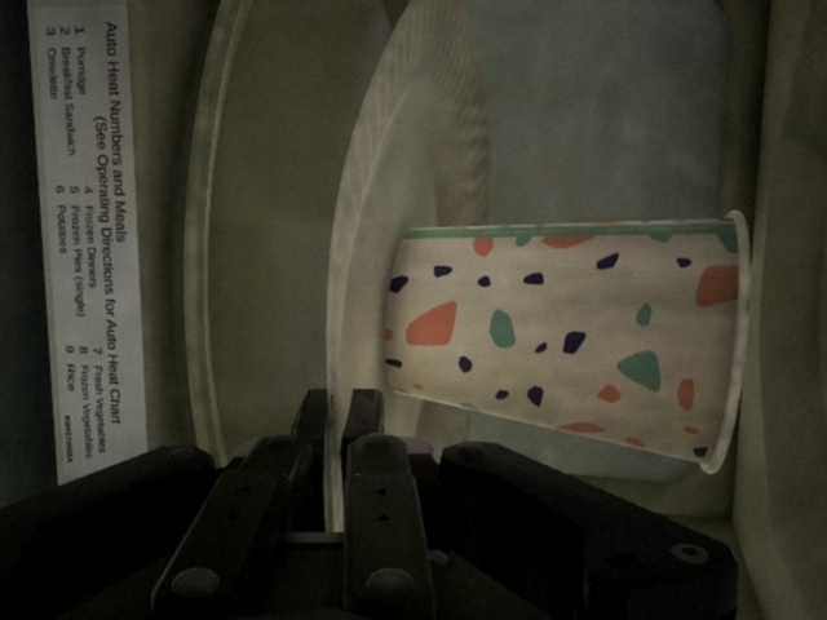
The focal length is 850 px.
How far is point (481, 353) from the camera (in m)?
0.271
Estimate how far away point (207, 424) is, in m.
0.236
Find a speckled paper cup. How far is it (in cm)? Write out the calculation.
Position in the image: (574, 326)
Edges: (386, 314), (746, 344)
Size in the image = √((746 − 386)² + (344 − 314)²) = 361 px
Real size ≈ 11.1 cm
Depth = focal length × real size / size in the image = 850 × 11.1 / 361 = 26.1 cm
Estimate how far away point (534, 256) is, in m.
0.272
